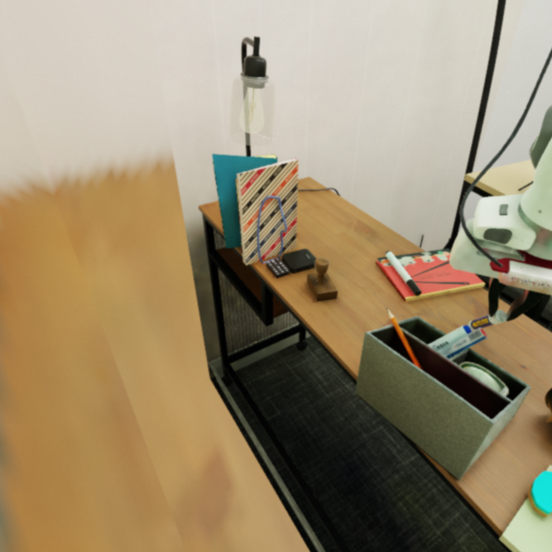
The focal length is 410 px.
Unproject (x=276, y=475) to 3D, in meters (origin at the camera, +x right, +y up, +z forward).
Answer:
(0.001, -0.575, 1.189)

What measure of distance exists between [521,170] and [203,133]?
3.058 ft

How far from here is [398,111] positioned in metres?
1.338

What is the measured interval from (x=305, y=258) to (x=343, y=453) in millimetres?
778

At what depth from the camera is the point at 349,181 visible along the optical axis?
1396 mm

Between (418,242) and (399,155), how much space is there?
1.654 ft

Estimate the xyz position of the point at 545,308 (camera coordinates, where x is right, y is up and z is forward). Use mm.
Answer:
(1253, -149, 1862)

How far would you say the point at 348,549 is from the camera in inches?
39.51

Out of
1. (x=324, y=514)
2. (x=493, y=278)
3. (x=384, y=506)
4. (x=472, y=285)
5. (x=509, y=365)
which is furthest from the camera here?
(x=384, y=506)

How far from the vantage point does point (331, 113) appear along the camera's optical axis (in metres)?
1.206

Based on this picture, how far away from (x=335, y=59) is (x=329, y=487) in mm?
1249

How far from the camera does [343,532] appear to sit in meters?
1.151

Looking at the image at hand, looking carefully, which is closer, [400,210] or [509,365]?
[509,365]

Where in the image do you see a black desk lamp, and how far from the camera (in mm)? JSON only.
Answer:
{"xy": [256, 118], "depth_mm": 827}

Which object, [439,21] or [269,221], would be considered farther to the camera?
[439,21]

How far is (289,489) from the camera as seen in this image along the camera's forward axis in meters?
1.246

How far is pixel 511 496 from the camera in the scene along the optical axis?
50.1 centimetres

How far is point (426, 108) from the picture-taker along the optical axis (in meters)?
1.398

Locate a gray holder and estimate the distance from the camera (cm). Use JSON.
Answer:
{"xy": [453, 418], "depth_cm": 47.8}
